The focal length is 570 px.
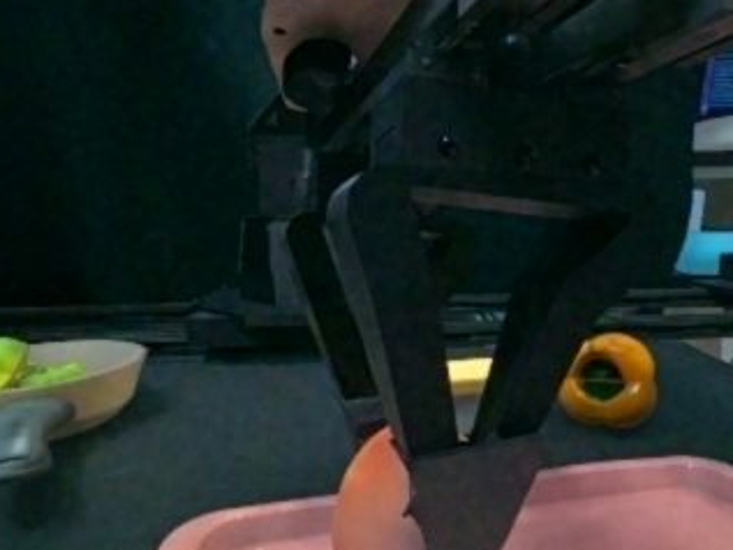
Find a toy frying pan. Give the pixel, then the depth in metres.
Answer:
(54, 410), 0.279 metres

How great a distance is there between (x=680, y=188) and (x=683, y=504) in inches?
25.57

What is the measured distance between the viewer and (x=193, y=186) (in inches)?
27.72

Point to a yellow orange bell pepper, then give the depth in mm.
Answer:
(602, 398), 287 mm

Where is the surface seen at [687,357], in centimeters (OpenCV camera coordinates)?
(25.5, 6.5, 42.0)

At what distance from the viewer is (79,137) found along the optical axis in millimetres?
678

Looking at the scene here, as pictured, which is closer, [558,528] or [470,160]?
[470,160]

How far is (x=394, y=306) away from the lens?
0.271 ft

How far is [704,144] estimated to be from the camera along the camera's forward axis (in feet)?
3.31

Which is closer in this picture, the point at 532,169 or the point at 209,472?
the point at 532,169

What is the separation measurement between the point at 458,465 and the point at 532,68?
0.219ft

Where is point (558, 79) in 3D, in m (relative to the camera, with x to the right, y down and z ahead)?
(0.031, -0.030, 0.089)

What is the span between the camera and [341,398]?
5.98 inches

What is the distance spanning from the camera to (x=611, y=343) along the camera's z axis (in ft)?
0.92

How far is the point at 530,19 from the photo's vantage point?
6.7 cm

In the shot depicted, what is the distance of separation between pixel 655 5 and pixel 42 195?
0.74 metres

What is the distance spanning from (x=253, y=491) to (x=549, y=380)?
18.0 centimetres

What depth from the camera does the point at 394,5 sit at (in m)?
0.12
